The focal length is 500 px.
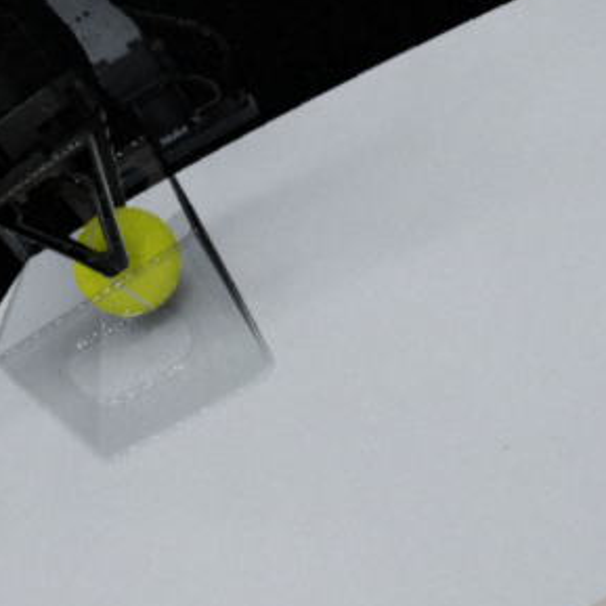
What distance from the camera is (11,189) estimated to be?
192mm

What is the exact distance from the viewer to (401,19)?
1.376m

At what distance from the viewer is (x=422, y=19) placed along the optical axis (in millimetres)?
1395

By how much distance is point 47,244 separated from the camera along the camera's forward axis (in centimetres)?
22.1

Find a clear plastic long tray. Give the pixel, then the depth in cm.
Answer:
[133, 344], 27.8 cm

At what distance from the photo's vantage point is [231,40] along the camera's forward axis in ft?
4.382

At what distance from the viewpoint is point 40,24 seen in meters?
1.182

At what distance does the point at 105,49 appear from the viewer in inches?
18.64

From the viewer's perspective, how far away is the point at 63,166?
0.195 m
